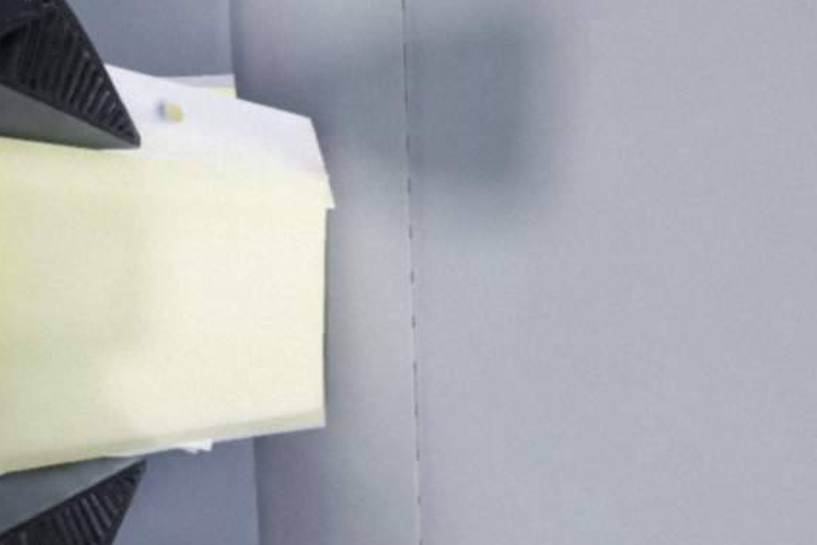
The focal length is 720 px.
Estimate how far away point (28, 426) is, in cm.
16.9
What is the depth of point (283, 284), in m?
0.219
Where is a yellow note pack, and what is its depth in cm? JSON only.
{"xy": [109, 331], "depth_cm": 18.2}
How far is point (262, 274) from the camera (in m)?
0.214
